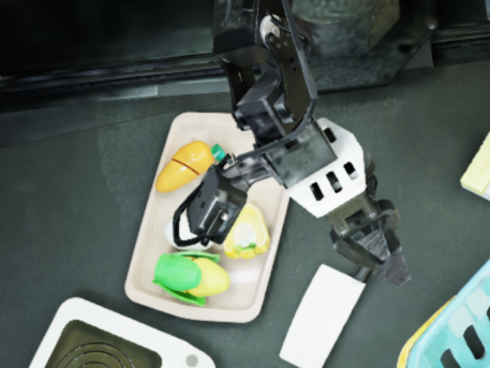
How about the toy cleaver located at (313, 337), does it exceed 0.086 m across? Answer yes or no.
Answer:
No
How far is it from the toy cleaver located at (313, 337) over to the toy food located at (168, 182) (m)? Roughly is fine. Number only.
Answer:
0.2
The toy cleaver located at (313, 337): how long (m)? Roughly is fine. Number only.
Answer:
0.1
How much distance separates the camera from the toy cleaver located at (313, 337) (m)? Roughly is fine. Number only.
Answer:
1.3
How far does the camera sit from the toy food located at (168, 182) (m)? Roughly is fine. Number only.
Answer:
1.3
